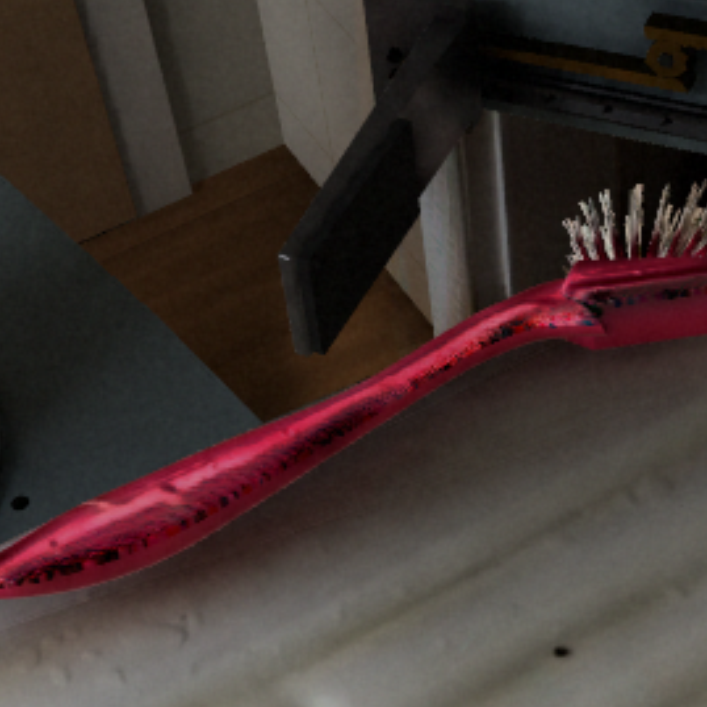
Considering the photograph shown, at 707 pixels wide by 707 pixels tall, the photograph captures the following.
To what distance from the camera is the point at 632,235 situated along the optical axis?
0.523m

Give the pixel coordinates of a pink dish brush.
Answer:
[229, 479]

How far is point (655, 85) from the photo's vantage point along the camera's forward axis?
41.5 centimetres

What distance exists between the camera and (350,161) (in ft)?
1.263

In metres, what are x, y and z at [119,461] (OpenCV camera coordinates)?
(-0.153, 0.070, 1.118)

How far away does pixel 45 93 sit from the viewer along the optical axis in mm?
1638

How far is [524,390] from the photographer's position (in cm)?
52.9

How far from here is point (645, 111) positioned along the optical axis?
16.71 inches

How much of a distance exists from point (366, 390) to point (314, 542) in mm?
48

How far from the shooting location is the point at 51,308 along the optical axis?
4.005ft

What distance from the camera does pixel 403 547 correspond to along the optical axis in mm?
499

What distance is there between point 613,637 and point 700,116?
159 mm

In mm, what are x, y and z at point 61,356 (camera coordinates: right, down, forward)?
(-202, 2, 1188)
